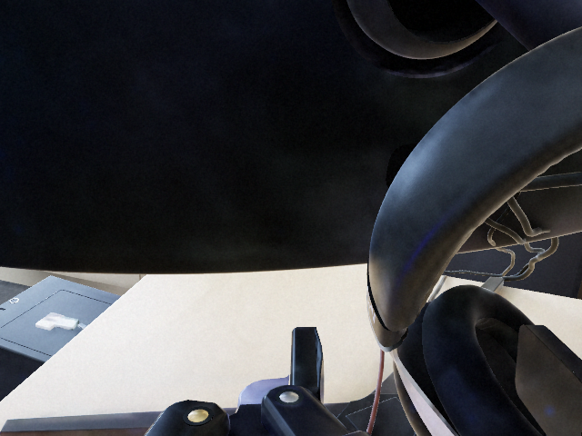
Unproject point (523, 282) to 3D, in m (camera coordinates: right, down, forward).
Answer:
(0.702, 0.196, 1.666)

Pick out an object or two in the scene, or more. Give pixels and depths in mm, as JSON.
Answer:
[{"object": "mouse cable", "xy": [374, 408], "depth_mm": 418}]

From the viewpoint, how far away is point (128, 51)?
0.301 m

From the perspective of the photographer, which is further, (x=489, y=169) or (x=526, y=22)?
(x=526, y=22)

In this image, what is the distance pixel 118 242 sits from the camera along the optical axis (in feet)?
1.253

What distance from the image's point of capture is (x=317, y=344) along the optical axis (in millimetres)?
146

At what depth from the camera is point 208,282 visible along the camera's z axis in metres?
0.632

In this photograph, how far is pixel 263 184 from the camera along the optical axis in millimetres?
357

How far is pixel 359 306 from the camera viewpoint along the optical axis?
595 mm

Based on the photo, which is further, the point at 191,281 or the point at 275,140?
the point at 191,281

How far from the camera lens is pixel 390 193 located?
0.670ft

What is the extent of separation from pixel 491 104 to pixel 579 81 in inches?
0.99

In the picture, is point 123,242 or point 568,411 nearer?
point 568,411

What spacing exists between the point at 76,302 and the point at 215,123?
3.013 ft

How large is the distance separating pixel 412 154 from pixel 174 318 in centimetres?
42.2

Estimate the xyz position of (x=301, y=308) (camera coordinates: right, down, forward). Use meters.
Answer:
(0.011, 0.097, 0.589)

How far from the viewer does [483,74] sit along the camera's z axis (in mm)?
339

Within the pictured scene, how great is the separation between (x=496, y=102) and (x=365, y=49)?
0.164 m
